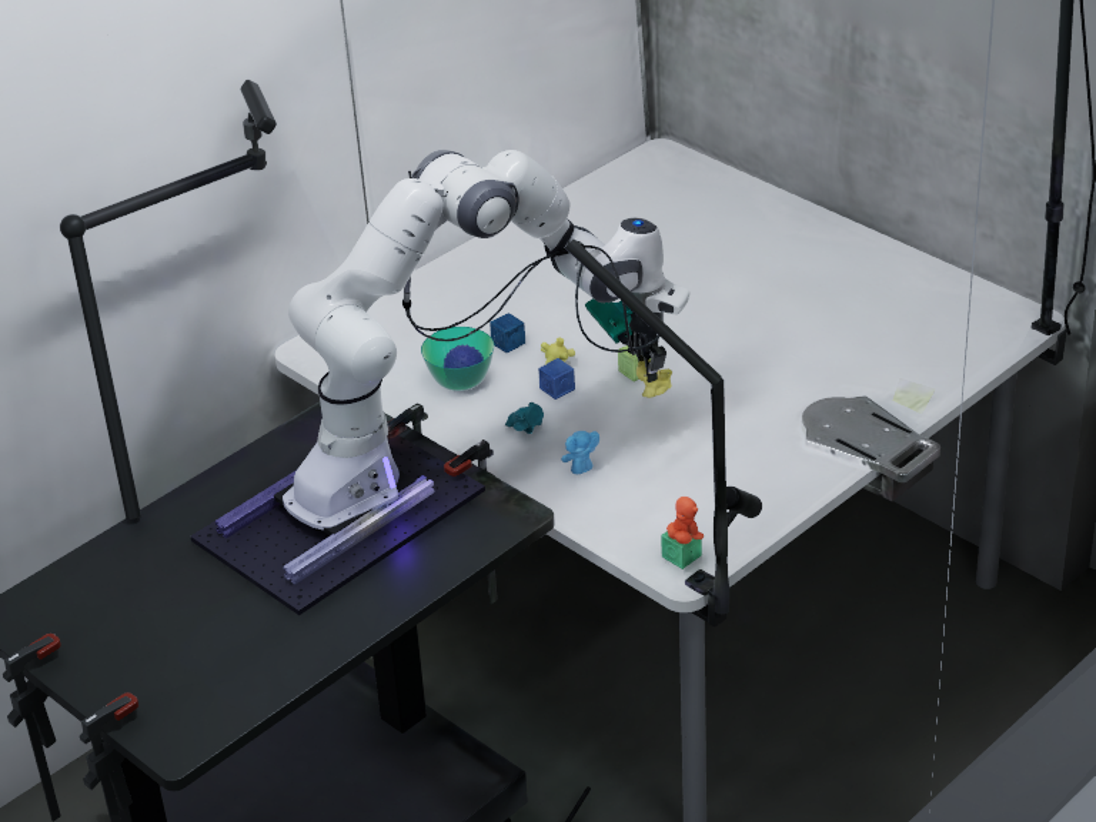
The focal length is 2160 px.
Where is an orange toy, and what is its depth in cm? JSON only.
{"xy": [688, 530], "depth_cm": 396.0}
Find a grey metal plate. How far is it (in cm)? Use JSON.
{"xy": [909, 460], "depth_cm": 421.1}
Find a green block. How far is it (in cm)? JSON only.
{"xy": [677, 552], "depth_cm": 397.5}
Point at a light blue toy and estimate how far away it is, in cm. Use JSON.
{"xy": [585, 445], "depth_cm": 419.0}
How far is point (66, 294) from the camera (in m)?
4.162
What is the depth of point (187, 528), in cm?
398.2
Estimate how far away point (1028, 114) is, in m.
4.400
